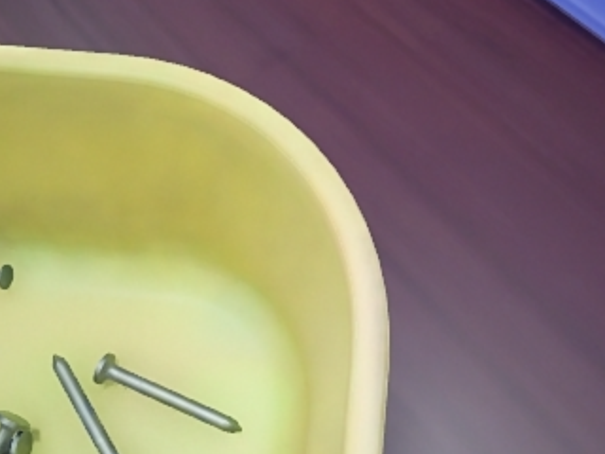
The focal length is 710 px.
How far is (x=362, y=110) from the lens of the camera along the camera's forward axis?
0.955 feet

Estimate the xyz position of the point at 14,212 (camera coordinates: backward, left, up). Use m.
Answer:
(-0.166, 0.066, 0.003)

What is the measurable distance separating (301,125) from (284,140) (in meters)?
0.172

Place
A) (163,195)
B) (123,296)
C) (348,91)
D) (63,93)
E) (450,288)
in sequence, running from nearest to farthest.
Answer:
(63,93) → (163,195) → (123,296) → (450,288) → (348,91)

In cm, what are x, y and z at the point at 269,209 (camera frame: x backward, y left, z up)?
(-13.6, 0.6, 0.3)

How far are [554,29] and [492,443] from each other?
18.7 cm

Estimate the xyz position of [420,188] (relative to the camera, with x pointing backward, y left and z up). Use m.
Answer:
(-0.270, -0.045, 0.015)

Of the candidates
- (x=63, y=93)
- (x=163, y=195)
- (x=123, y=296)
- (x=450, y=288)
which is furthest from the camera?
(x=450, y=288)

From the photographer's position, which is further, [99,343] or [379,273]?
[99,343]

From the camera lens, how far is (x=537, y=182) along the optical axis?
0.269 meters

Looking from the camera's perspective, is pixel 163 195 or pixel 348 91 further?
pixel 348 91

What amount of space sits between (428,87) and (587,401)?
14.0 centimetres

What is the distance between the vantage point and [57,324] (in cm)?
17.4

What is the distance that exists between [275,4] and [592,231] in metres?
0.172

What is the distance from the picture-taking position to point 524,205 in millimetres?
264

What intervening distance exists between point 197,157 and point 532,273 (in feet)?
0.501

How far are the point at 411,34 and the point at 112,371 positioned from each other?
211 mm

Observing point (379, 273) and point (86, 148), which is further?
point (86, 148)

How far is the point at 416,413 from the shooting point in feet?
0.739

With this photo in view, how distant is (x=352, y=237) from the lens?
0.110 metres

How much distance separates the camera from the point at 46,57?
12.9 centimetres

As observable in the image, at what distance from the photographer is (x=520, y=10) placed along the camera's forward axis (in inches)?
12.51

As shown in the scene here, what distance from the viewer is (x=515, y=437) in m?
0.220
